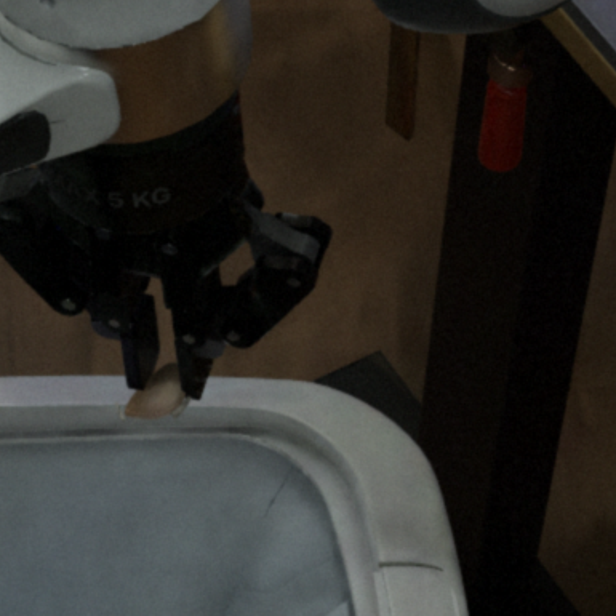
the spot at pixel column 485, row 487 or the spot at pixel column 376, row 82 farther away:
spot at pixel column 376, row 82
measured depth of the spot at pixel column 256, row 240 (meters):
1.05
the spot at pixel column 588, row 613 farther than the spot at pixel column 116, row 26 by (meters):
1.06
